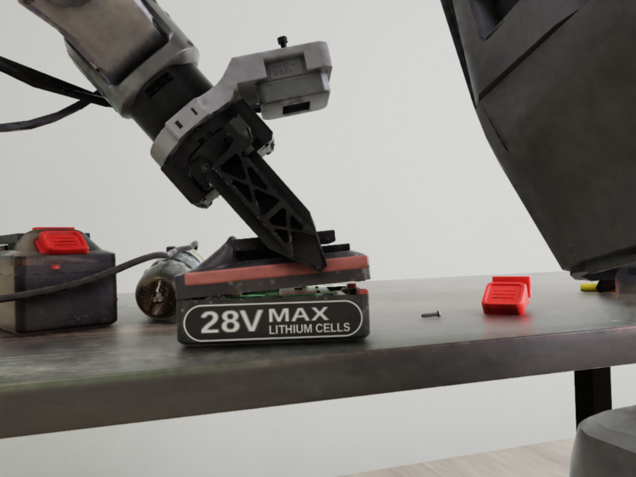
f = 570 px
Less than 3 feet from the camera: is that where the dark cable at (169,254) is? (Y/N) -> Y
Less than 0.6 feet from the camera: is that where the red latch button at (497,296) is? (Y/N) -> N
Less than 5.3 feet from the camera: is that where the spot at pixel (446,104) is? (Y/N) -> N
Less than 3 feet from the camera: is that where the spot at pixel (384,204) is? (Y/N) -> N
Less than 3 feet from the camera: is that where the spot at pixel (51,148) is? (Y/N) -> N
